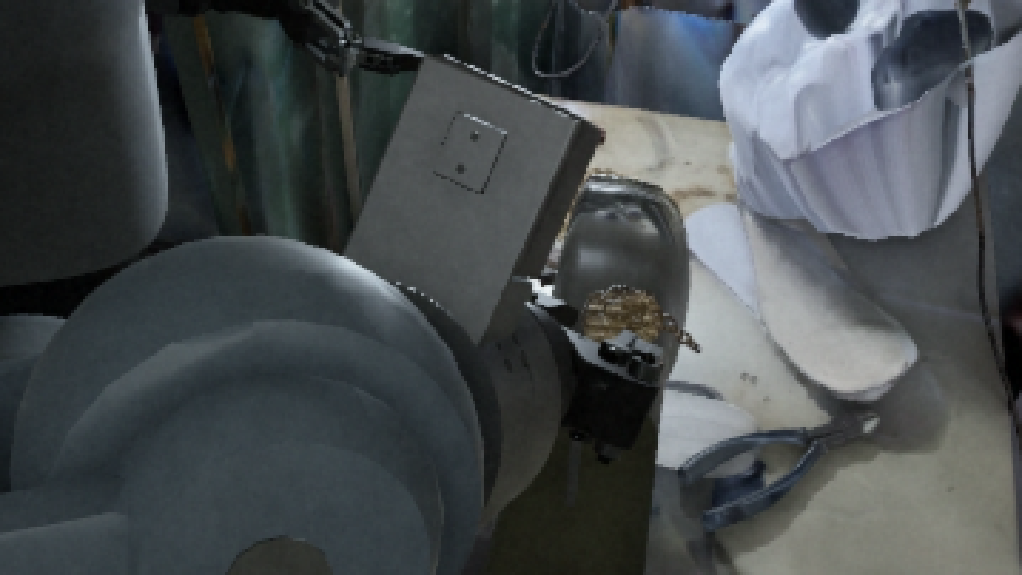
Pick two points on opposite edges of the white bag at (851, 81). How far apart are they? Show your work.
True span ~ 21.9 cm
Edge pixels: (735, 43), (1001, 132)
Span in the image = sqrt((1001 - 735)**2 + (132 - 43)**2) = 280 px
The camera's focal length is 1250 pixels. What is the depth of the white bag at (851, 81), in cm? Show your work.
Distance from the camera = focal length * true span / span in the image = 1250 * 21.9 / 280 = 97.8 cm
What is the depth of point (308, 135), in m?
1.300
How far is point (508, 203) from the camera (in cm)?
29.7
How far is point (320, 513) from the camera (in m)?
0.221
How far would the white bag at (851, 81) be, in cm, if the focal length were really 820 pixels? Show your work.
Distance from the camera = focal length * true span / span in the image = 820 * 21.9 / 280 = 64.1 cm
